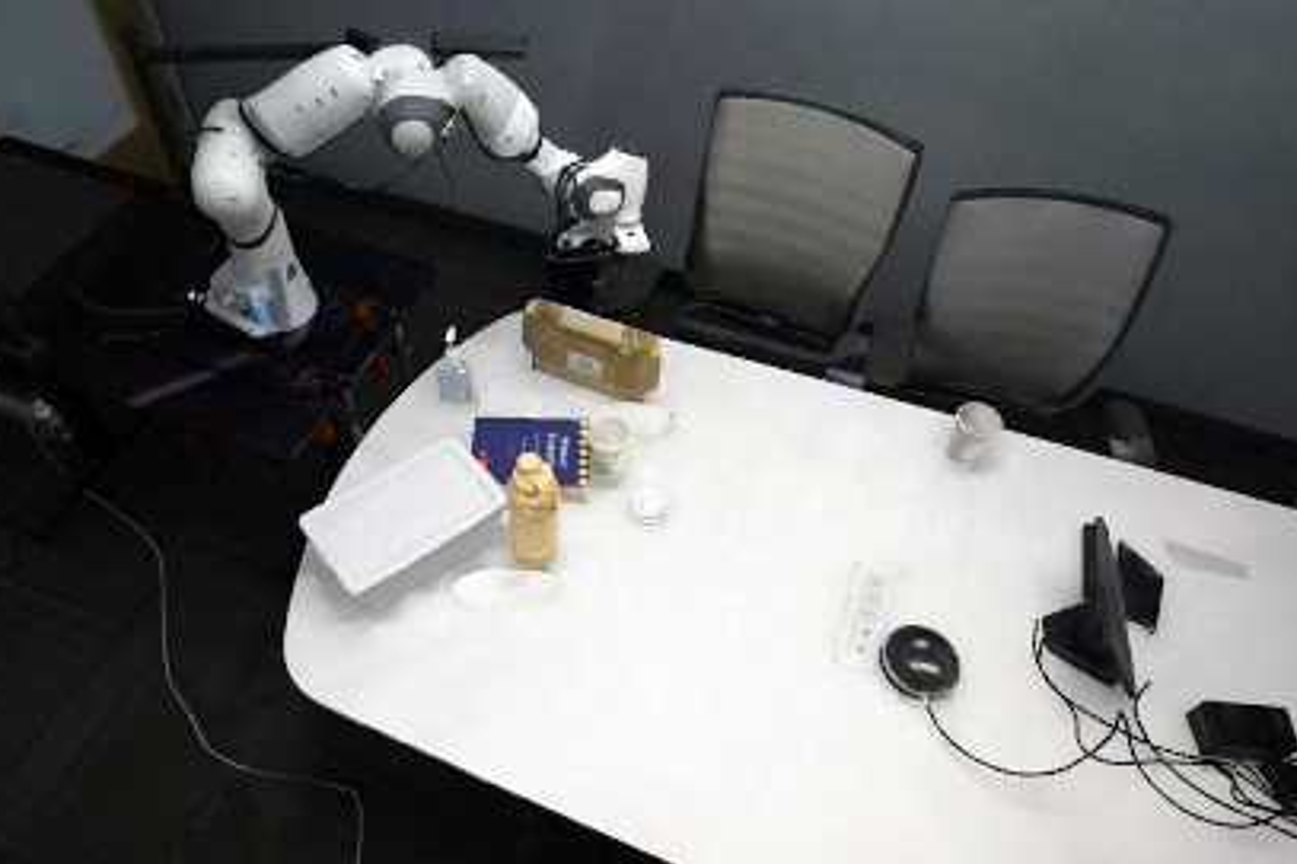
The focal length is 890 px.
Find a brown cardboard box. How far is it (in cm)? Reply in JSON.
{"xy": [635, 368], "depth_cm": 184.6}
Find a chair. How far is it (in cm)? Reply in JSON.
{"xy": [1027, 275], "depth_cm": 217.2}
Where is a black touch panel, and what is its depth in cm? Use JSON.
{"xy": [1075, 632], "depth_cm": 160.7}
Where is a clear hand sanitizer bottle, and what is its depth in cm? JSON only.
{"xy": [463, 393], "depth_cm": 189.7}
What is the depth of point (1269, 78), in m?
2.127
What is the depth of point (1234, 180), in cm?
232.0
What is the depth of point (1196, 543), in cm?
177.9
